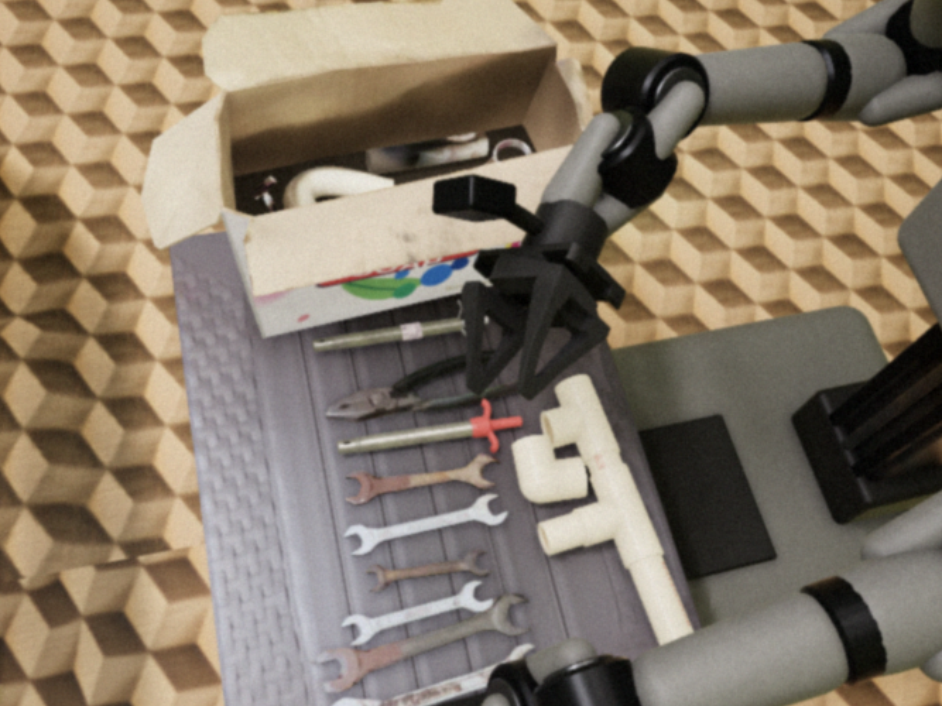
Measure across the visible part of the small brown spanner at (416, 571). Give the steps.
Actual size ≈ 9.0 cm
Edge pixels: (377, 577), (475, 564)
Apparent size = √((475 − 377)² + (577 − 564)²) = 99 px
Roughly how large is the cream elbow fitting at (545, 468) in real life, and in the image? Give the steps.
Actual size ≈ 6.4 cm
Edge pixels: (517, 474), (583, 461)
Apparent size = √((583 − 517)² + (474 − 461)²) = 67 px
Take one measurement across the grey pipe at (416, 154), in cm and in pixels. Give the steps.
Actual size ≈ 12.4 cm
Edge pixels: (365, 163), (488, 143)
Apparent size = √((488 − 365)² + (163 − 143)²) = 125 px
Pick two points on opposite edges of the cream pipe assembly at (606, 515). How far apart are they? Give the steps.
Actual size ≈ 10.3 cm
Edge pixels: (541, 543), (642, 500)
Apparent size = √((642 − 541)² + (543 − 500)²) = 110 px
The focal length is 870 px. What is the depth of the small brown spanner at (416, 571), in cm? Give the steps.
Distance from the camera = focal length × actual size / apparent size = 870 × 9.0 / 99 = 79.1 cm
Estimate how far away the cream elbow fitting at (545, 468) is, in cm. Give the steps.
Distance from the camera = focal length × actual size / apparent size = 870 × 6.4 / 67 = 83.1 cm
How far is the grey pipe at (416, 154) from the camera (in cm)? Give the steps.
Distance from the camera = focal length × actual size / apparent size = 870 × 12.4 / 125 = 86.3 cm
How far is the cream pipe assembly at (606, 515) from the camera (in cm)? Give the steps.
Distance from the camera = focal length × actual size / apparent size = 870 × 10.3 / 110 = 81.5 cm
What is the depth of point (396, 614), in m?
0.77
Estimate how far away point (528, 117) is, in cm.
89.0
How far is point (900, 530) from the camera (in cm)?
54.3
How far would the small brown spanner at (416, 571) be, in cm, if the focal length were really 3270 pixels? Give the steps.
Distance from the camera = focal length × actual size / apparent size = 3270 × 9.0 / 99 = 297.3 cm
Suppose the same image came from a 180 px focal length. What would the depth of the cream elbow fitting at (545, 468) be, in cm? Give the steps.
Distance from the camera = focal length × actual size / apparent size = 180 × 6.4 / 67 = 17.2 cm
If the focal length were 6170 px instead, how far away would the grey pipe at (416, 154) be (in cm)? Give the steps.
Distance from the camera = focal length × actual size / apparent size = 6170 × 12.4 / 125 = 612.1 cm
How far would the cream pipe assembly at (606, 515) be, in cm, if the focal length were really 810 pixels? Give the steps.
Distance from the camera = focal length × actual size / apparent size = 810 × 10.3 / 110 = 75.8 cm
